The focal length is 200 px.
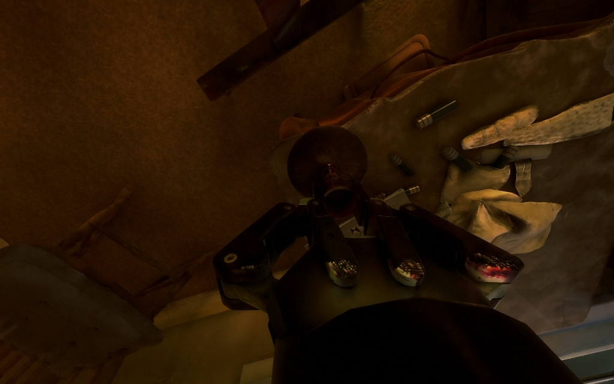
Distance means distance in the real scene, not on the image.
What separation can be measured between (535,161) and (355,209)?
0.34 meters

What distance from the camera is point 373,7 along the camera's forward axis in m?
0.67

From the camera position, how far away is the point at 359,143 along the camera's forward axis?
0.720ft

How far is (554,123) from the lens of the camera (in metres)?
0.27

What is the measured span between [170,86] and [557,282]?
1.23 m

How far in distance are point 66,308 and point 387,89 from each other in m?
1.03

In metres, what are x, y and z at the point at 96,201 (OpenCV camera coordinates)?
(-0.986, 0.046, 0.934)

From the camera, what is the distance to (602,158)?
30.0 cm

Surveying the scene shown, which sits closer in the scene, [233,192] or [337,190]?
[337,190]

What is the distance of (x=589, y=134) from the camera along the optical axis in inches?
10.92

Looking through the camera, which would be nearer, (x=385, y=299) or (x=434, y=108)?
(x=385, y=299)

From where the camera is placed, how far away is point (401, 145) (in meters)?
0.28

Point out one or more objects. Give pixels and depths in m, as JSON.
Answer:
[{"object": "large white cloth", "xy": [508, 228], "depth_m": 0.254}, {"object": "grey chair cushion", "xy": [60, 332], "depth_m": 0.631}]

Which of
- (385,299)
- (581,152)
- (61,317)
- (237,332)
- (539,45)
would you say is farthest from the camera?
(237,332)

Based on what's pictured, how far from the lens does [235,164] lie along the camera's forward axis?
87.8 cm

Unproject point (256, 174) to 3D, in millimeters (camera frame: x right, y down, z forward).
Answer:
(-226, -80, 899)

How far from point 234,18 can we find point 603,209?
1020 millimetres

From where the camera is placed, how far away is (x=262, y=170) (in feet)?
2.93
